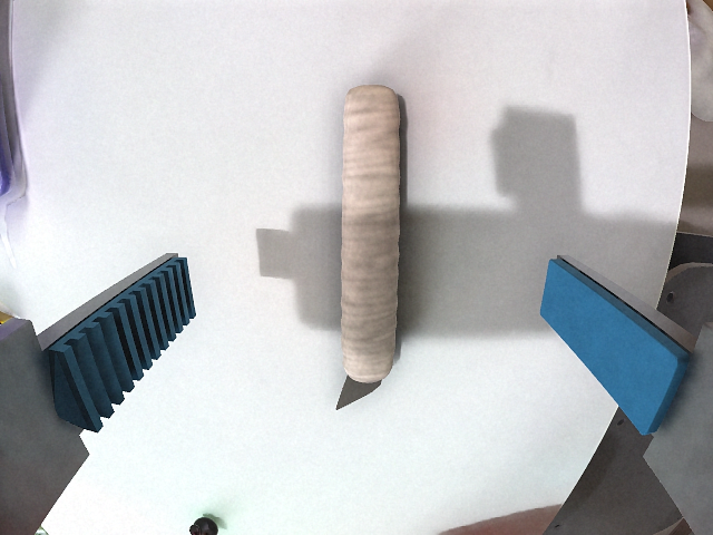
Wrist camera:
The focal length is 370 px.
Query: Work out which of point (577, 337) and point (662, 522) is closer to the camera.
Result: point (577, 337)
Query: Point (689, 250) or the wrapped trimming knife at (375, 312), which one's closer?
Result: the wrapped trimming knife at (375, 312)
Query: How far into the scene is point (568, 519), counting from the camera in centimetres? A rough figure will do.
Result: about 34 centimeters
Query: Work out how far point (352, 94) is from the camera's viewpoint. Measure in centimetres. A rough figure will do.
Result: about 10 centimeters
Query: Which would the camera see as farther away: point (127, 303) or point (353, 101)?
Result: point (353, 101)
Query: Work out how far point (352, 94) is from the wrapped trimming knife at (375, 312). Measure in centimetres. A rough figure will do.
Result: about 7 centimeters
